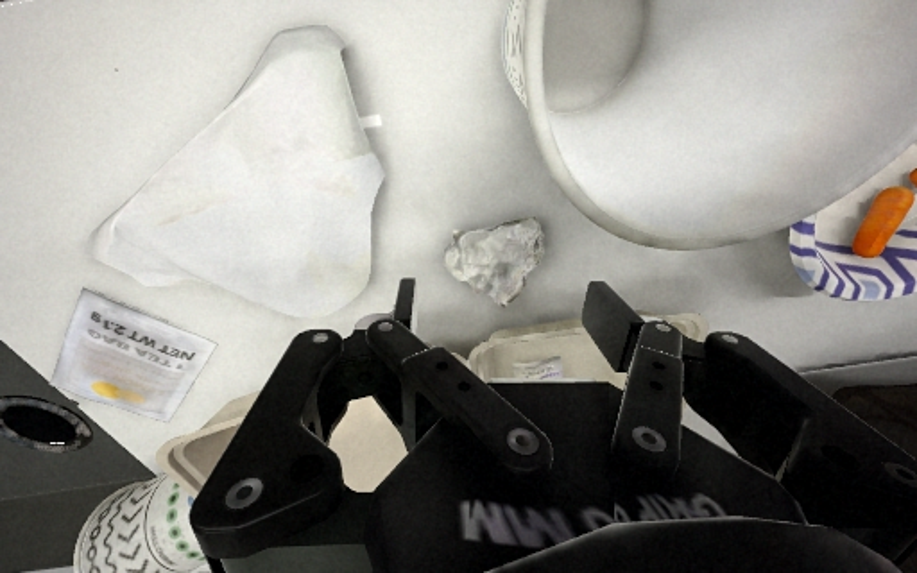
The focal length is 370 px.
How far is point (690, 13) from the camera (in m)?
0.129
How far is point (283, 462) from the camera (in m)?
0.068
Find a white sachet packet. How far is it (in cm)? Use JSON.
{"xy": [104, 353], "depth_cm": 24.0}
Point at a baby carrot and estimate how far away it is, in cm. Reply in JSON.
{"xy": [891, 213], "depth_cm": 19.6}
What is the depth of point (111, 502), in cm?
29.1
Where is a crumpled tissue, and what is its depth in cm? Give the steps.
Location: (498, 274)
Edge pixels: (456, 231), (531, 268)
Apparent size = √((531 − 456)² + (268 − 231)²) = 84 px
True size ≈ 4.5 cm
Depth = focal length × true size / apparent size = 370 × 4.5 / 84 = 19.8 cm
